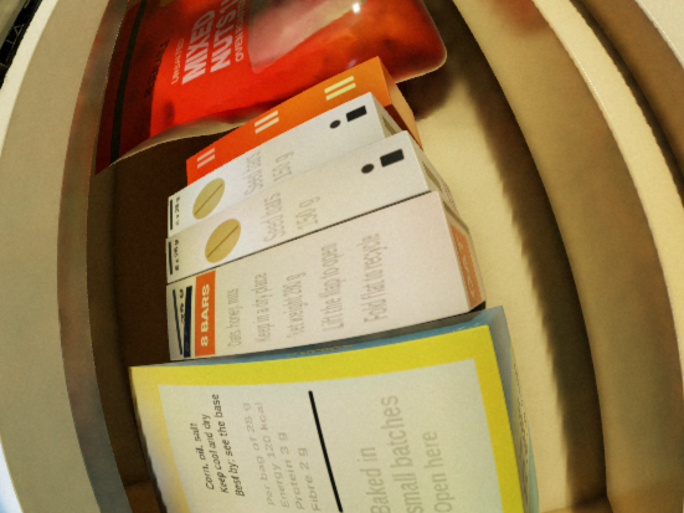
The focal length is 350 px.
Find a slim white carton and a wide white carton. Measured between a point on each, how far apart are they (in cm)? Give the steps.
Slim white carton: pixel (366, 169), depth ≈ 14.3 cm
Wide white carton: pixel (382, 260), depth ≈ 13.4 cm
Difference across the image ≈ 3.7 cm
Depth difference = 14.3 - 13.4 = 0.9 cm
Distance = sqrt(difference across the image^2 + depth difference^2) = sqrt(3.7^2 + 0.9^2) = 3.8 cm
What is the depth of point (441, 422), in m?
0.086
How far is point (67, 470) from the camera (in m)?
0.085
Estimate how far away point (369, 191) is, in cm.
14.1
